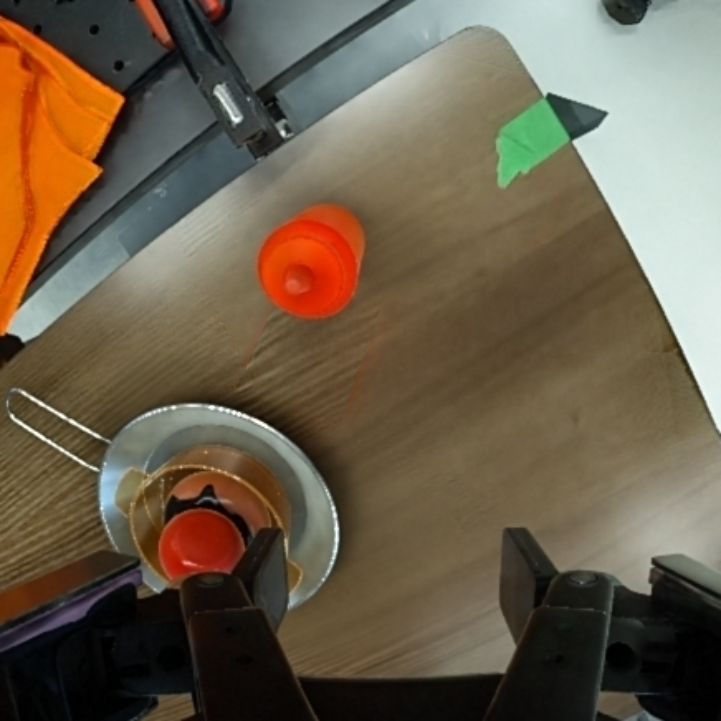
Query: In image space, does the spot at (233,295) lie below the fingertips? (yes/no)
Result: No.
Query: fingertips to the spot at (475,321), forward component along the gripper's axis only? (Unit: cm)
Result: 15.1 centimeters.
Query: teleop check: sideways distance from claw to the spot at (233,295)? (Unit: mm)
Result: 79 millimeters to the left.
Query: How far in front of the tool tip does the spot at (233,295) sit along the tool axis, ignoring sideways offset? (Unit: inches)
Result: 6.0 inches.
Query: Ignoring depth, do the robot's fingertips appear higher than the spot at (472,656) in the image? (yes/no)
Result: Yes.
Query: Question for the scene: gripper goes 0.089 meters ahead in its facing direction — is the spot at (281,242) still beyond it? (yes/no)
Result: No.
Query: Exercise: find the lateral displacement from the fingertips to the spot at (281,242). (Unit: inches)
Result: 1.4 inches to the left.
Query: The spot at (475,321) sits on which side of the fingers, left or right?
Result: Right.
